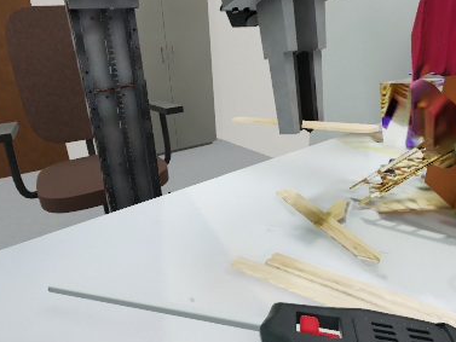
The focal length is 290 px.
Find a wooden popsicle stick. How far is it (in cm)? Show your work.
Position in the image: (309, 123)
Opposite edges: (302, 124), (378, 129)
Size in pixels = √((378 - 302)² + (129 - 124)²) = 76 px
Physical size ≈ 4.1 cm
Distance = focal length · physical size / size in pixels = 290 · 4.1 / 76 = 15.6 cm
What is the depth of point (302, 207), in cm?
29.3
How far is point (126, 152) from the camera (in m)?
0.727
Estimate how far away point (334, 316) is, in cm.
15.3
